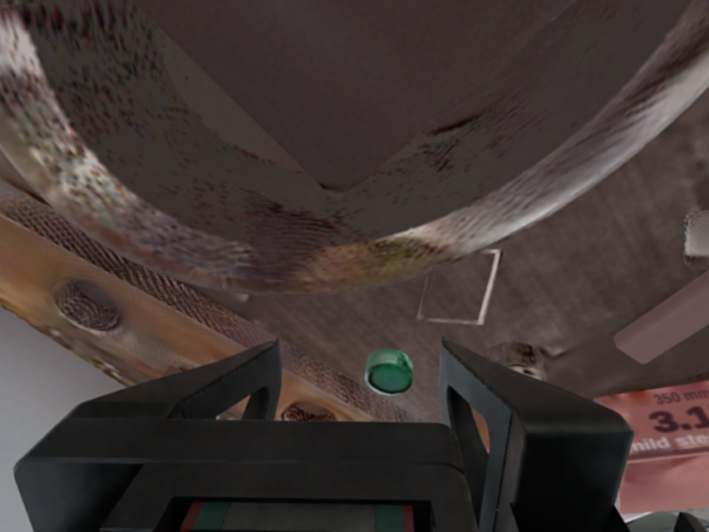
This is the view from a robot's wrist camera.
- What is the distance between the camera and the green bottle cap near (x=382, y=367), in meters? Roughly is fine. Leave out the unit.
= 0.25
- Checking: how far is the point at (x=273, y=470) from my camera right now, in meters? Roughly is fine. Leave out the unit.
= 0.06
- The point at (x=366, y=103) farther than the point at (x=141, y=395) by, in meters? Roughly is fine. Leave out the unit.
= 0.05
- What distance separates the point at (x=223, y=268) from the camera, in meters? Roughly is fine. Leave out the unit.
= 0.14
